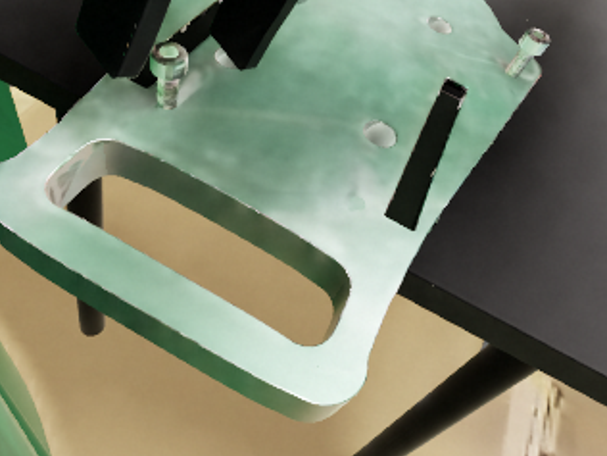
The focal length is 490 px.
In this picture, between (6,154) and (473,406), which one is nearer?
(473,406)

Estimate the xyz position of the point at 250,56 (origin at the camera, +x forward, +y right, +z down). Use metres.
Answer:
(0.161, -0.018, -0.058)

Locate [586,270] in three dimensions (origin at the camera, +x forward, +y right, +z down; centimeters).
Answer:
(21.3, 12.2, 1.7)

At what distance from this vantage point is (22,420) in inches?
17.62

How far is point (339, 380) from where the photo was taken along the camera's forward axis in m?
0.141

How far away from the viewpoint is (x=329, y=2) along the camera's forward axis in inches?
9.46

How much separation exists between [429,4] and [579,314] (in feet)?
0.577

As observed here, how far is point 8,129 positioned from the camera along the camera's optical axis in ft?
2.744

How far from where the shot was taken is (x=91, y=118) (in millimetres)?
167

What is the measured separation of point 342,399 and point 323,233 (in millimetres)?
52

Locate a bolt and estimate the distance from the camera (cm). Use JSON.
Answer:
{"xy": [168, 54], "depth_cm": 16.4}

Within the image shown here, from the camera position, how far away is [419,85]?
221 mm

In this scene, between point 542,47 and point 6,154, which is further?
point 6,154

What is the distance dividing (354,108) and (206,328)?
0.111 metres

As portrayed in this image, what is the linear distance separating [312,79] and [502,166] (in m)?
0.104

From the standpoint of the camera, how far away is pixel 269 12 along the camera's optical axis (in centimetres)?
15.1

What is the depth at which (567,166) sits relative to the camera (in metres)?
0.248
